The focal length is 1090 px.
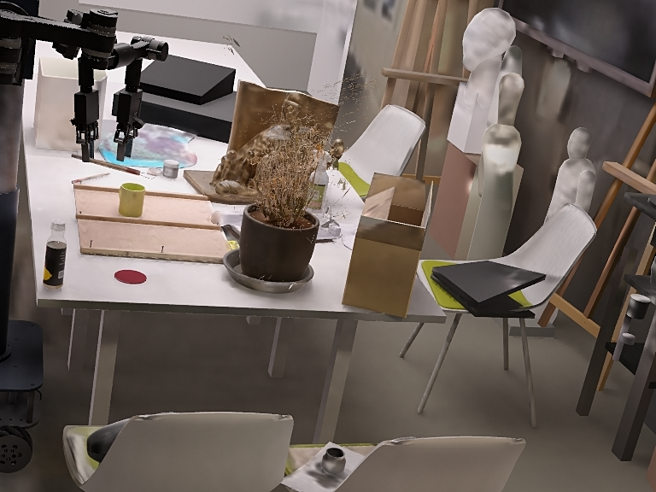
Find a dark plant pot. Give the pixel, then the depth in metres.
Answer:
(289, 248), 3.134 metres

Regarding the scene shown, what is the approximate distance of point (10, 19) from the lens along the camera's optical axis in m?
2.731

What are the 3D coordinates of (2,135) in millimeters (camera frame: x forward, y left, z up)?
(3206, 960, 326)

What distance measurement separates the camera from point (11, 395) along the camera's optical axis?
11.480 feet

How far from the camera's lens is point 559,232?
4.355 metres

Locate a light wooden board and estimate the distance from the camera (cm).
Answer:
[182, 225], 352.8 cm

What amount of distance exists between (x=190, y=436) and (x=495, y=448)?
686 mm

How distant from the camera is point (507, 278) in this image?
4.090 meters

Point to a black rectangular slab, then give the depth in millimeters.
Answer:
(486, 295), 4014 millimeters

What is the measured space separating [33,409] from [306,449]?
1080mm

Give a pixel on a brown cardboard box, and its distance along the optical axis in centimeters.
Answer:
[387, 256], 313.1 centimeters

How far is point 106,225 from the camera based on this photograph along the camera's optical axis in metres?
3.431

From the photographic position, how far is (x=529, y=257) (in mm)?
4460

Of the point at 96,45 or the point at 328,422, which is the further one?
the point at 328,422

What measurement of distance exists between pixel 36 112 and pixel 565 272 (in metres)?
2.089

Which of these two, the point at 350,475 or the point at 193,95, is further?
the point at 193,95

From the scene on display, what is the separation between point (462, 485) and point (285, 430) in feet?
1.449

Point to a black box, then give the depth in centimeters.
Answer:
(194, 79), 477.3 centimeters

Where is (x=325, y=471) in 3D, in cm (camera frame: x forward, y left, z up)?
(280.1, 0.5, -58.2)

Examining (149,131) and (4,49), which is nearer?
(4,49)

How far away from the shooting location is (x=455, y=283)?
413.4 centimetres

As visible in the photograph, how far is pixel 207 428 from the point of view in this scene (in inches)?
91.87
